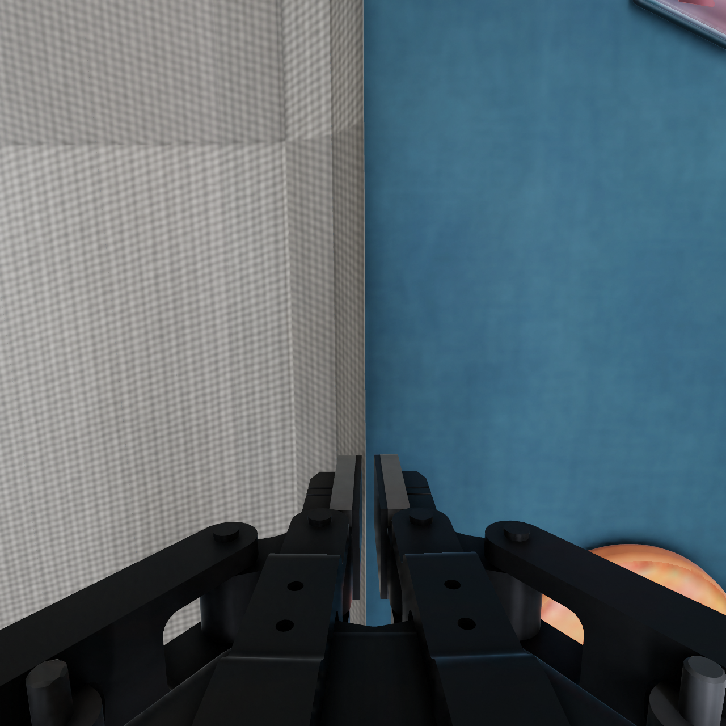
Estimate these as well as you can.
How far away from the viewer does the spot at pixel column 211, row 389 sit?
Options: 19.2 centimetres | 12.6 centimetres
19.2 centimetres
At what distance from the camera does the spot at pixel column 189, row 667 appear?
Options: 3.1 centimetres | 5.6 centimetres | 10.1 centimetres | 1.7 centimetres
10.1 centimetres
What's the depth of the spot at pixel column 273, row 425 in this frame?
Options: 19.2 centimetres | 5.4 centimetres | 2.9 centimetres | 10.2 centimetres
19.2 centimetres
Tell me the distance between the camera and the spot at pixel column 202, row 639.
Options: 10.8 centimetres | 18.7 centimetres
10.8 centimetres
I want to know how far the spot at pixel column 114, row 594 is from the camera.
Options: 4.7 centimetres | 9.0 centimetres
9.0 centimetres
